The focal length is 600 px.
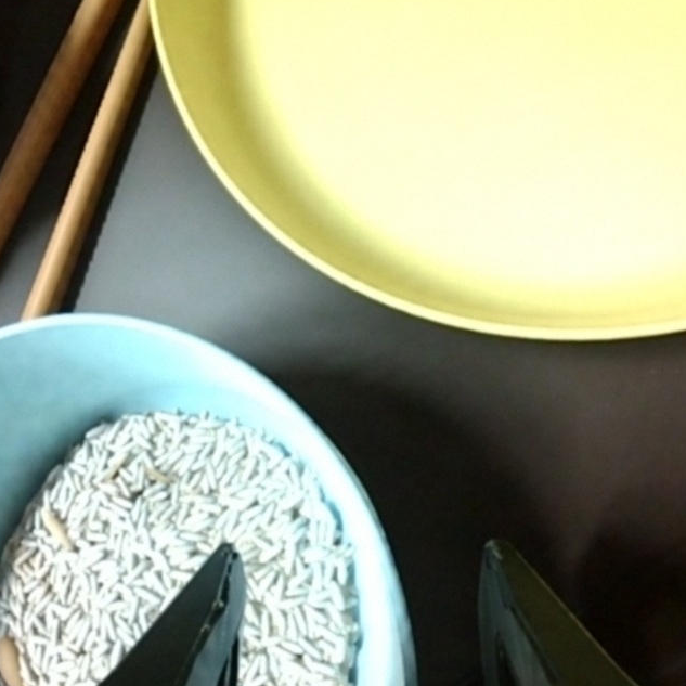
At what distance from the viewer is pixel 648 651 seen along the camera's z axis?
11.1cm

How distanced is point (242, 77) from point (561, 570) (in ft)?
0.454

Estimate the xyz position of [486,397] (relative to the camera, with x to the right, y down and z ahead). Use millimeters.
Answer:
(32, 12, 135)

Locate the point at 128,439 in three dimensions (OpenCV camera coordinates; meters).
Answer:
(-0.052, 0.023, 0.142)

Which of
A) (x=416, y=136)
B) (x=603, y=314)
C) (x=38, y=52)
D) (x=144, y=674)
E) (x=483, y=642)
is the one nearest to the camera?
(x=144, y=674)

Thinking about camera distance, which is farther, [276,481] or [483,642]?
[276,481]

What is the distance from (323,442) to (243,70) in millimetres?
105

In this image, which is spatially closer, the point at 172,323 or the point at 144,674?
the point at 144,674

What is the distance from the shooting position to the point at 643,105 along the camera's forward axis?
5.15 inches

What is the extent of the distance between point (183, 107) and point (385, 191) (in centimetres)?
4.8

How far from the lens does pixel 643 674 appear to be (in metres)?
0.109

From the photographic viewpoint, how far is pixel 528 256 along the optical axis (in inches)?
5.22

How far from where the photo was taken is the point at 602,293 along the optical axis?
127 mm

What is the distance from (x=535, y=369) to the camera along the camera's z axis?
133 millimetres

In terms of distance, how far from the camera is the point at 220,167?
129mm

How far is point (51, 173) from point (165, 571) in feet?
0.369

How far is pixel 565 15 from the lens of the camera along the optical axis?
0.137 metres
